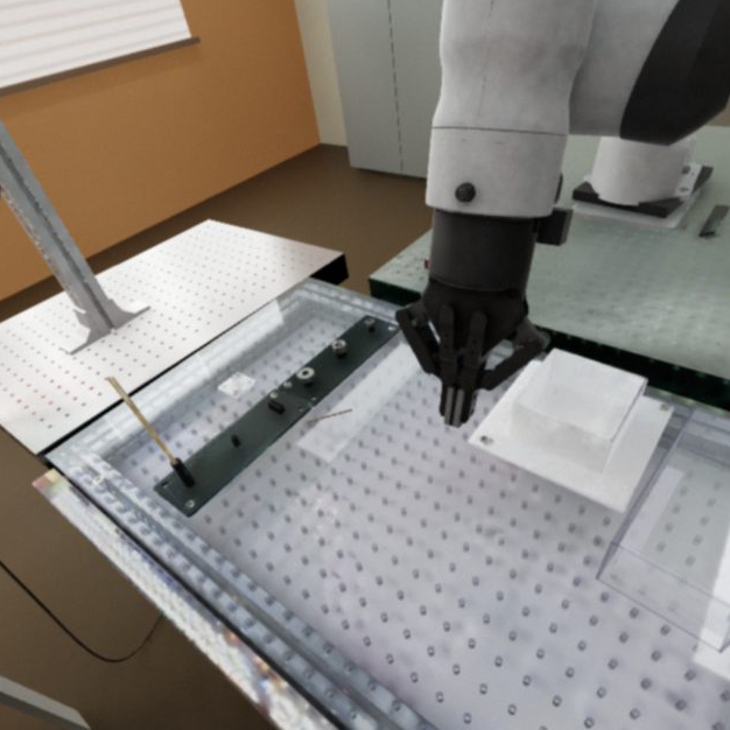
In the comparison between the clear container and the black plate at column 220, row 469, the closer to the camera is the clear container.
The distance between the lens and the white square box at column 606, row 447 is 472 millimeters.
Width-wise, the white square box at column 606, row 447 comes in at 175 millimeters.
